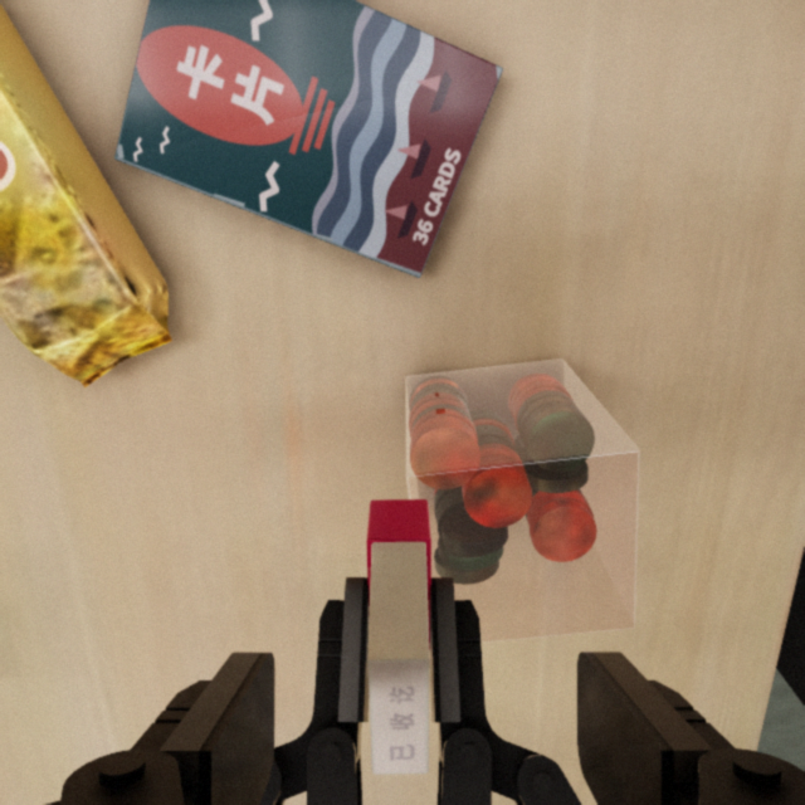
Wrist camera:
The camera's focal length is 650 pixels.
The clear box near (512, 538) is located 133 mm from the end effector's fingertips.
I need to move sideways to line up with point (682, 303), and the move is 137 mm to the right.
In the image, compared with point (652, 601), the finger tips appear lower.
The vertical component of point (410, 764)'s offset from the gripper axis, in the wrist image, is 27 mm down.
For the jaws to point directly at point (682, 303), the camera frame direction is up.
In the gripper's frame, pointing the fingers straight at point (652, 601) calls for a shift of 147 mm to the right and 60 mm down.
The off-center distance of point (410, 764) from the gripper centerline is 2 mm to the left.
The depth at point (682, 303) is 326 mm.
